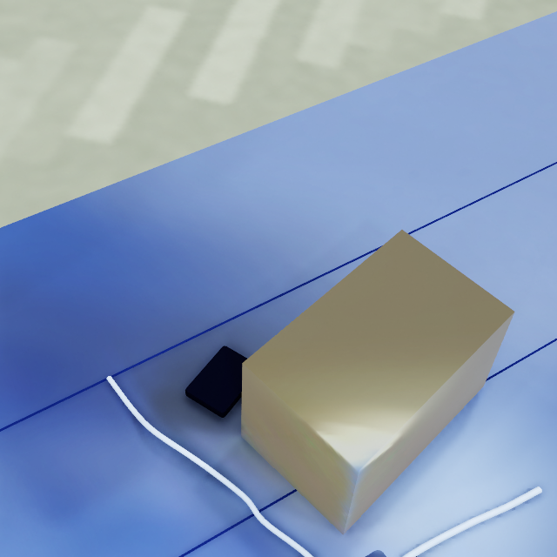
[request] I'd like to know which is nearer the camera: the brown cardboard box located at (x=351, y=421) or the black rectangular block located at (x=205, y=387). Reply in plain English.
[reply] Of the brown cardboard box located at (x=351, y=421) and the black rectangular block located at (x=205, y=387), the one in front from the camera's view is the brown cardboard box.
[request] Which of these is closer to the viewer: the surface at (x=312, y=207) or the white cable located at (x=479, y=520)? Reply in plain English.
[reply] Out of the surface at (x=312, y=207) and the white cable located at (x=479, y=520), closest to the camera is the white cable located at (x=479, y=520).
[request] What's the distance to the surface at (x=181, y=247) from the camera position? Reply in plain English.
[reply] The surface at (x=181, y=247) lies at roughly 101.7 cm from the camera.
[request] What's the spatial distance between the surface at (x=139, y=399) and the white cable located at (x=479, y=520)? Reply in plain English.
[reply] The vector from the surface at (x=139, y=399) to the white cable located at (x=479, y=520) has a length of 35.4 cm.
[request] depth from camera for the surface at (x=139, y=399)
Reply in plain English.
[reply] In this image, the depth of the surface at (x=139, y=399) is roughly 88.4 cm.
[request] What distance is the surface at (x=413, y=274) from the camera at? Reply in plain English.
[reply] From the lens, the surface at (x=413, y=274) is about 83.4 cm away.
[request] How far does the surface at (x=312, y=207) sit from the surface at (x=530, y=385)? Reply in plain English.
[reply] Between the surface at (x=530, y=385) and the surface at (x=312, y=207), the distance is 33.8 cm.
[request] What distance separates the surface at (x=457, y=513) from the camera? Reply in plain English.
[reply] The depth at the surface at (x=457, y=513) is 82.0 cm.
